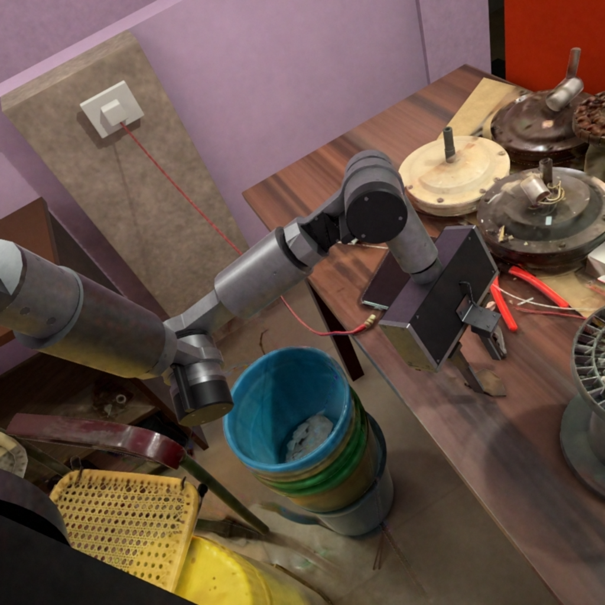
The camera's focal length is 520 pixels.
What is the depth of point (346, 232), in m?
0.465
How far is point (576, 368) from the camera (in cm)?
48.3
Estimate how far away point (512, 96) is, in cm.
106.1
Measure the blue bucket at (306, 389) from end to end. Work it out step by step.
Physical span: about 26.3 cm
Opposite edges: (239, 459), (337, 362)
Span in the image = sqrt((337 - 239)^2 + (459 - 362)^2) = 138 px
